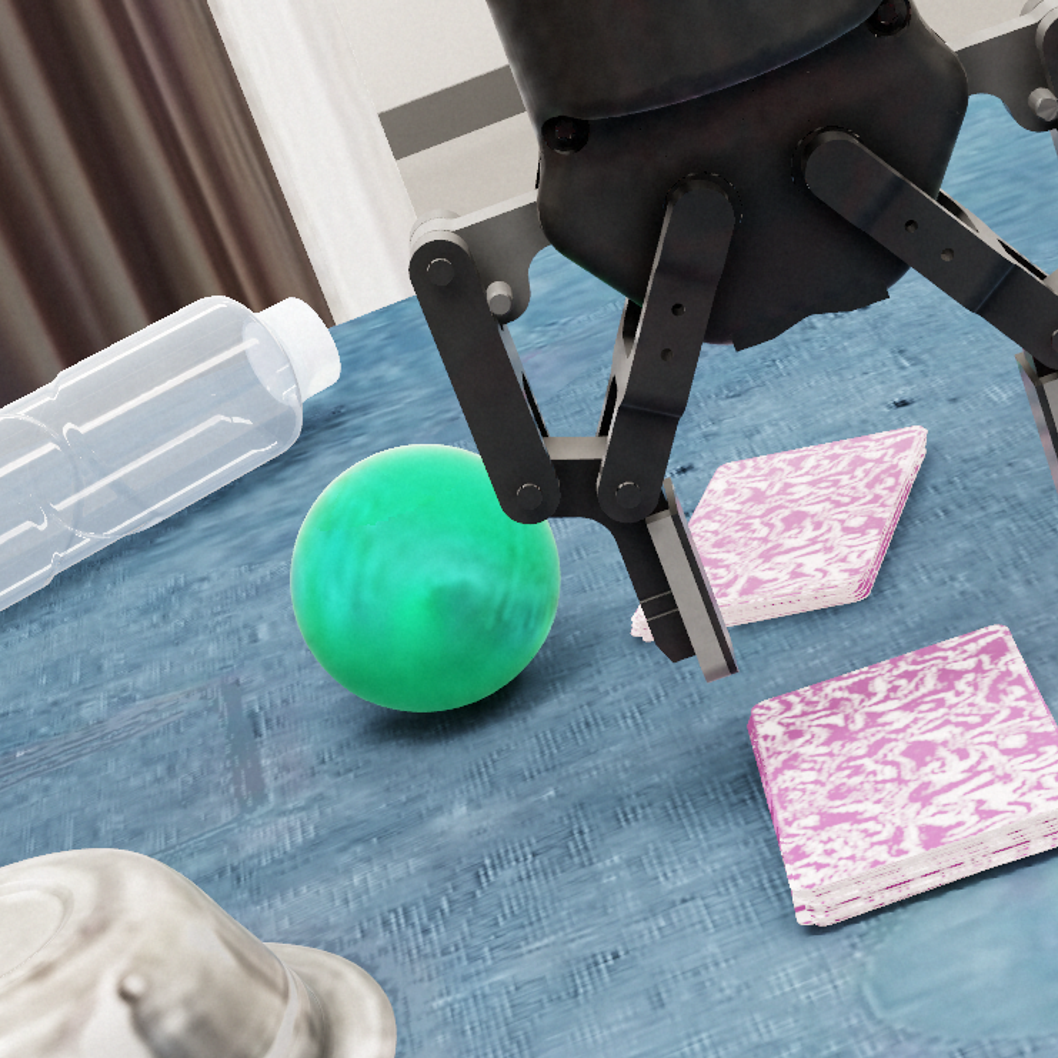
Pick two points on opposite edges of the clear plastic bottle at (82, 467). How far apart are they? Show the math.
Real span: about 5.2 cm
Opposite edges: (38, 388), (121, 536)
Span in the image = sqrt((121 - 38)^2 + (536 - 388)^2) = 170 px
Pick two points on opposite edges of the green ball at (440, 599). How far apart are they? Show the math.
Real span: about 6.2 cm
Opposite edges: (325, 489), (518, 674)
Span in the image = sqrt((518 - 325)^2 + (674 - 489)^2) = 267 px
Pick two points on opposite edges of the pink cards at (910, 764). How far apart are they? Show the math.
Real span: about 5.9 cm
Opposite edges: (769, 812), (1052, 718)
Span in the image = sqrt((1052 - 769)^2 + (812 - 718)^2) = 298 px
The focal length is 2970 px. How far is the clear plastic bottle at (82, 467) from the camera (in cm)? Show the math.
Depth = focal length * real span / span in the image = 2970 * 5.2 / 170 = 90.8 cm
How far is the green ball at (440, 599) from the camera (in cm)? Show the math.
Depth = focal length * real span / span in the image = 2970 * 6.2 / 267 = 69.0 cm
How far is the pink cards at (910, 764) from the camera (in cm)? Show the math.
Depth = focal length * real span / span in the image = 2970 * 5.9 / 298 = 58.8 cm
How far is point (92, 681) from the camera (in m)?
0.819
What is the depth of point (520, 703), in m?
0.705
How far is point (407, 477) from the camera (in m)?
0.688
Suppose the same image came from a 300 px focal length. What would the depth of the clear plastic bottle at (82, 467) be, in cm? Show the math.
Depth = focal length * real span / span in the image = 300 * 5.2 / 170 = 9.2 cm
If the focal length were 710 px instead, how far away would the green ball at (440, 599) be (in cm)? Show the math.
Depth = focal length * real span / span in the image = 710 * 6.2 / 267 = 16.5 cm
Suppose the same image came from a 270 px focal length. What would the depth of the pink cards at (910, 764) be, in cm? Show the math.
Depth = focal length * real span / span in the image = 270 * 5.9 / 298 = 5.3 cm
